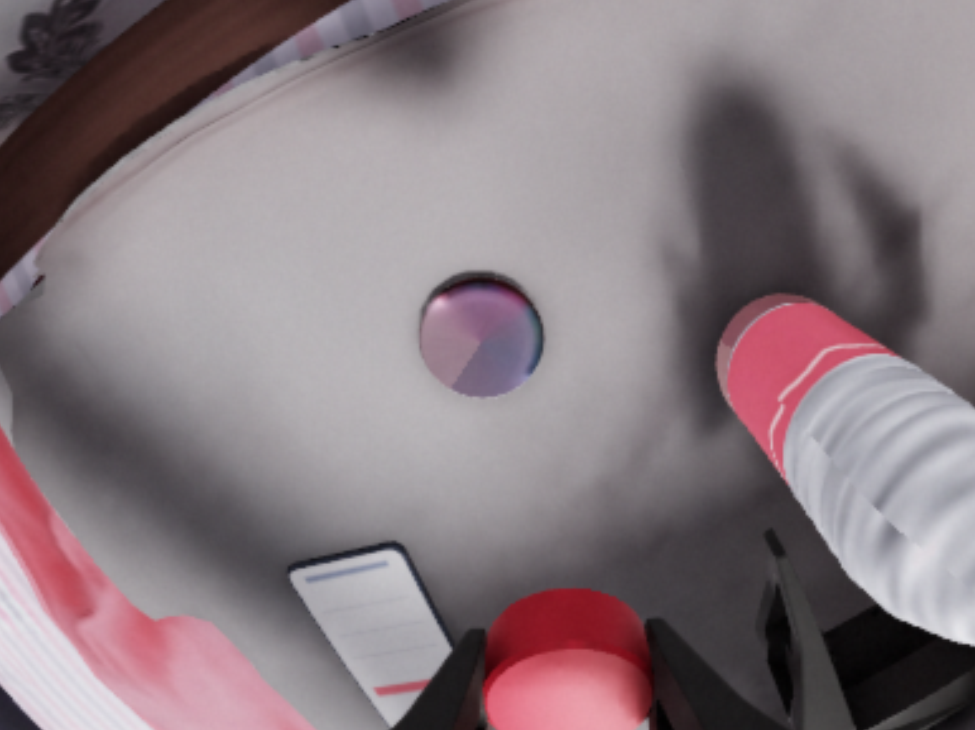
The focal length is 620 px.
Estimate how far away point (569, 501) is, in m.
0.305
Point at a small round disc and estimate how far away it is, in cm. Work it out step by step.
Position in the image: (483, 329)
Edge pixels: (419, 338), (544, 338)
Apparent size = 544 − 419 = 125 px
True size ≈ 5.4 cm
Distance = focal length × true size / apparent size = 620 × 5.4 / 125 = 26.8 cm
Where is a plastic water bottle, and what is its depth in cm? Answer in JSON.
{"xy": [880, 420], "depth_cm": 15.3}
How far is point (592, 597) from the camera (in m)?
0.101
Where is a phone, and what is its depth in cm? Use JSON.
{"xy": [347, 602], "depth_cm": 32.9}
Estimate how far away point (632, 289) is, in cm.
26.3
